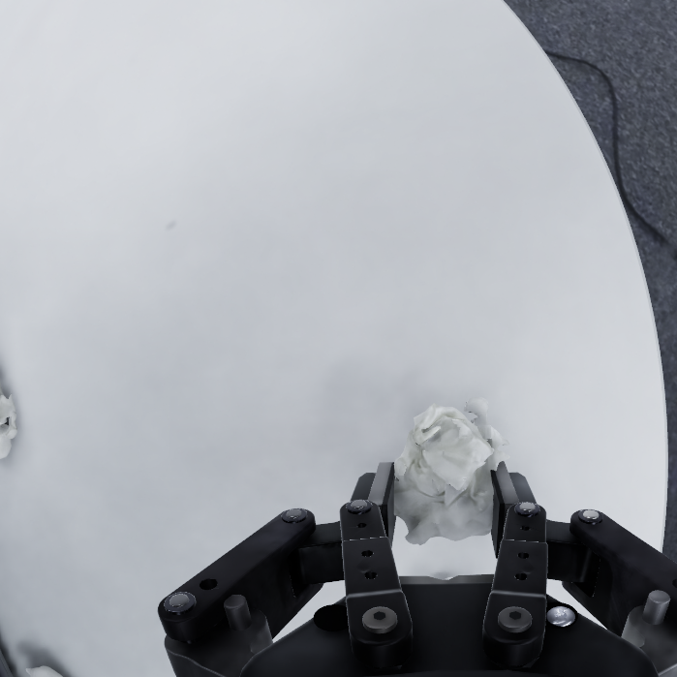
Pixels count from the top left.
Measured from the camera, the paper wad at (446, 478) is 14.8 cm away.
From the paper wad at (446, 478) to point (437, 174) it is 14.4 cm.
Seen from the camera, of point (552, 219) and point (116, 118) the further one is point (116, 118).
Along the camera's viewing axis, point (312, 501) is 22.4 cm out.
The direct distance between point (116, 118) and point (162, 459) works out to 20.4 cm.
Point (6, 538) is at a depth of 27.0 cm.
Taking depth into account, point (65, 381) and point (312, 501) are 16.3 cm apart.
